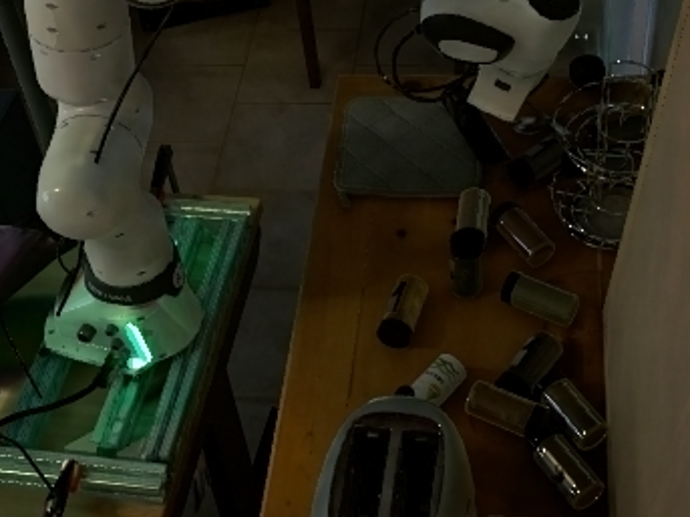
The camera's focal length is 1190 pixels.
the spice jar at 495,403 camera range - 140 centimeters
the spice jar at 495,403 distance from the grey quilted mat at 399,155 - 48 centimeters
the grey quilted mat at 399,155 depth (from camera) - 174 centimeters
